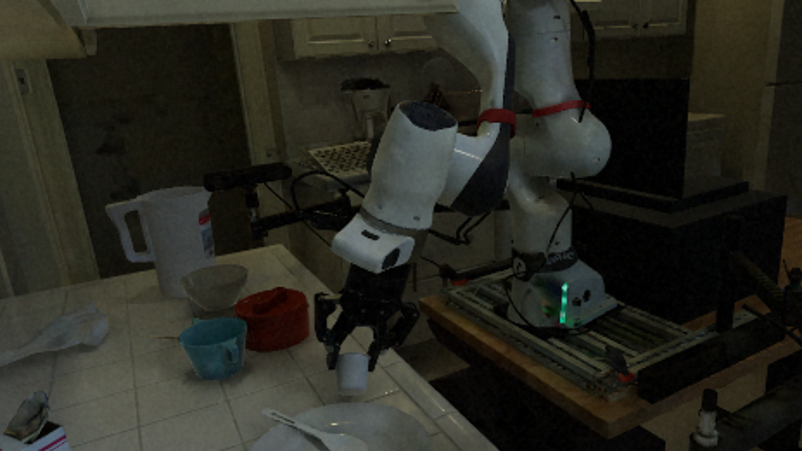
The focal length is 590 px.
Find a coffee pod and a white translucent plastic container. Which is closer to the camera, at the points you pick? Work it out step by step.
Coffee pod: pixel (351, 372), depth ≈ 76.0 cm
White translucent plastic container: pixel (175, 237), depth ≈ 115.1 cm
Compare the depths: 76.0 < 115.1
Answer: coffee pod
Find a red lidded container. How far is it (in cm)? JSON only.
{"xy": [287, 329], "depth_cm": 94.7}
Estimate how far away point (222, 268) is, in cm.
118.6
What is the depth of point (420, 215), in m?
0.684
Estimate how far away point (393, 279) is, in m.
0.711
